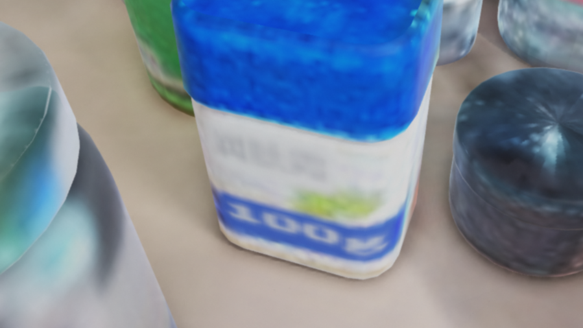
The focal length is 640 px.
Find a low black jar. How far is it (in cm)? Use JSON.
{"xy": [537, 148], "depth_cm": 17.8}
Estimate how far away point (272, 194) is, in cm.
17.9
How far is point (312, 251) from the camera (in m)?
0.192
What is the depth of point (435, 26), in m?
0.156
